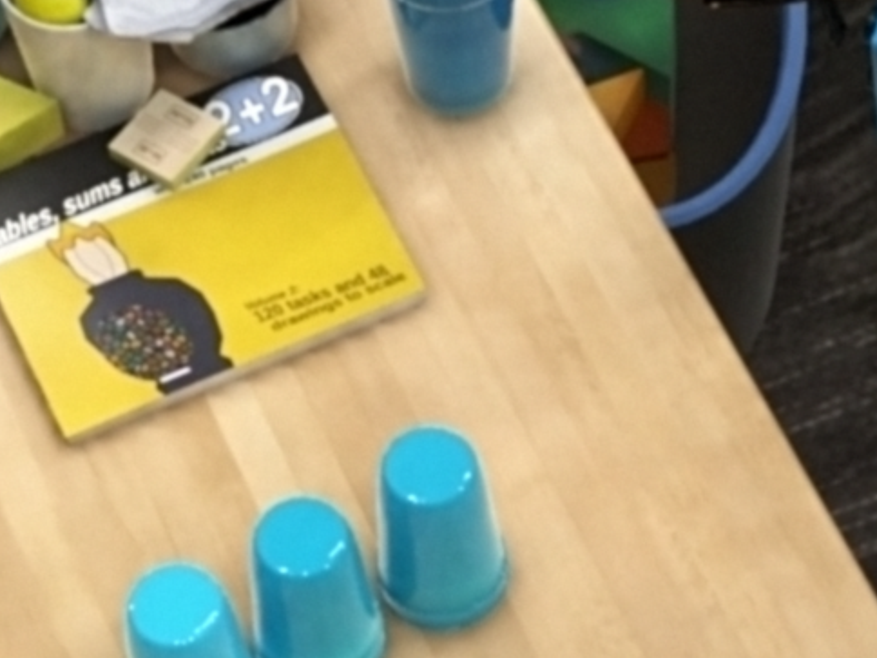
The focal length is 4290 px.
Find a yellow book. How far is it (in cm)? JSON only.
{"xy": [71, 256], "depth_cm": 252.0}
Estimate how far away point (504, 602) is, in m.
2.371
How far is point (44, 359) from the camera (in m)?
2.479
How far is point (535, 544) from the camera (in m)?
2.391
